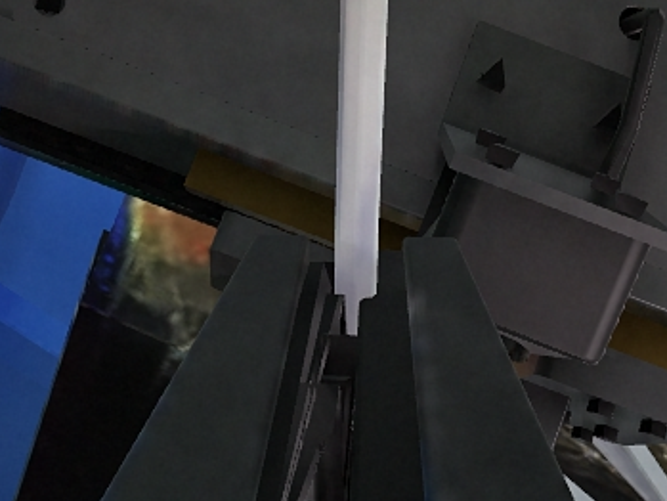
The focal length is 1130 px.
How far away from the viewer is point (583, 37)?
166mm

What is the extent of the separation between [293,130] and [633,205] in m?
0.05

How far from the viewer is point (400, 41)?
0.536ft

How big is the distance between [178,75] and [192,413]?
113 millimetres

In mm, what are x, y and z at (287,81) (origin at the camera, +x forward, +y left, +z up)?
(161, 7, 24)

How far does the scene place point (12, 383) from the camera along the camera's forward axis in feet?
1.43

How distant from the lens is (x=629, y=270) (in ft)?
0.43

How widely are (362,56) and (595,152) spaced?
0.10 meters

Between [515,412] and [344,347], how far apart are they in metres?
0.01

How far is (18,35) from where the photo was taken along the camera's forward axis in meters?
0.16

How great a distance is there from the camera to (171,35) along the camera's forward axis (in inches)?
6.31

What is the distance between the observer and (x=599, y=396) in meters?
0.16

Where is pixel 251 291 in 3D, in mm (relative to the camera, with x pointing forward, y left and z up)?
(69, 5, -2)

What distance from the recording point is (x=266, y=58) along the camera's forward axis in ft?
0.53

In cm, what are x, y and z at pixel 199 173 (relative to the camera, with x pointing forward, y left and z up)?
(16.2, 1.9, 1.1)

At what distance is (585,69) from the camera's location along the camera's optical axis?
16.3cm
